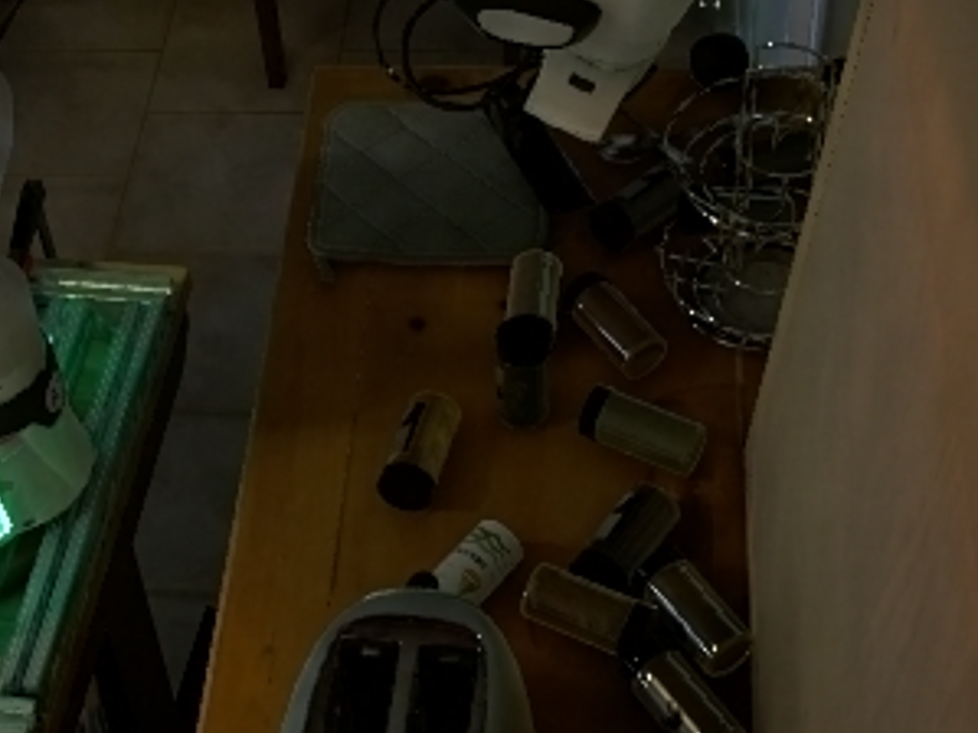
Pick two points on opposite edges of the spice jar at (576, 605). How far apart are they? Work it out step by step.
Physical size ≈ 7.6 cm
Edges: (527, 585), (624, 626)
Apparent size = sqrt((624 - 527)^2 + (626 - 585)^2) = 105 px
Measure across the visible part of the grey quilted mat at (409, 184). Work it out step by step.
Physical size ≈ 19.0 cm
Edges: (314, 195), (521, 173)
Apparent size = sqrt((521 - 314)^2 + (195 - 173)^2) = 208 px
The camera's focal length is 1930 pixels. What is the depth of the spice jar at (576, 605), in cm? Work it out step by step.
Distance = focal length * physical size / apparent size = 1930 * 7.6 / 105 = 139.7 cm
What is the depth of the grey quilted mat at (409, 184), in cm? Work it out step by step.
Distance = focal length * physical size / apparent size = 1930 * 19.0 / 208 = 176.3 cm
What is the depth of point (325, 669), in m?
1.206
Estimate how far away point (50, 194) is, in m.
3.114
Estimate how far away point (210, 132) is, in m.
3.181
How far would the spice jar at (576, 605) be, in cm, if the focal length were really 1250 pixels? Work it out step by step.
Distance = focal length * physical size / apparent size = 1250 * 7.6 / 105 = 90.5 cm
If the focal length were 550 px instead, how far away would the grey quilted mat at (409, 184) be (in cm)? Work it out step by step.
Distance = focal length * physical size / apparent size = 550 * 19.0 / 208 = 50.2 cm
